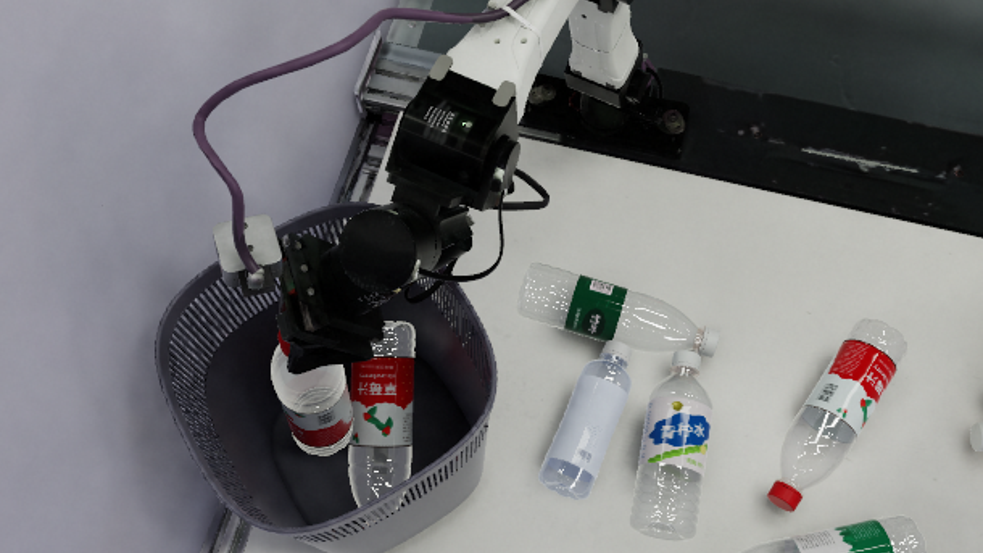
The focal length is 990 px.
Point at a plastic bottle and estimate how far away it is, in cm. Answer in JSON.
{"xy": [318, 424], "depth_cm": 93.2}
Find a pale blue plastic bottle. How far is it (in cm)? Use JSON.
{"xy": [580, 457], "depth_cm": 101.2}
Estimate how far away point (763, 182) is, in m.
1.195
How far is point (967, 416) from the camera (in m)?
1.083
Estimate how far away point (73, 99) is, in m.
0.690
